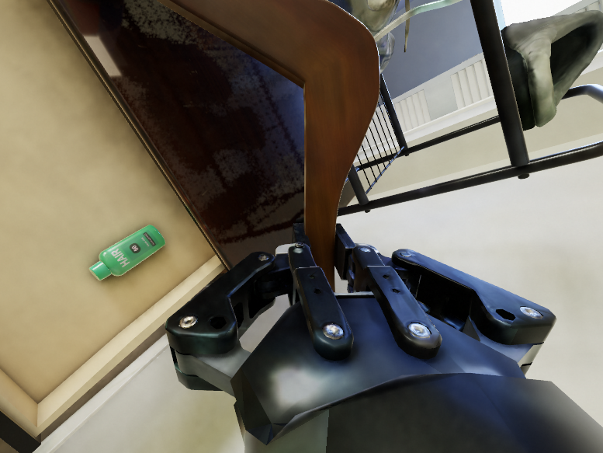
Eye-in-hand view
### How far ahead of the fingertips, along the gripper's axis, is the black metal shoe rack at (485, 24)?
0.116 metres or so.

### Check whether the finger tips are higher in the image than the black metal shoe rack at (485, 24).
No.

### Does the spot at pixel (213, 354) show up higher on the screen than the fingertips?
No.

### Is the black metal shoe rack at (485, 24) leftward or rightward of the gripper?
Looks like right.

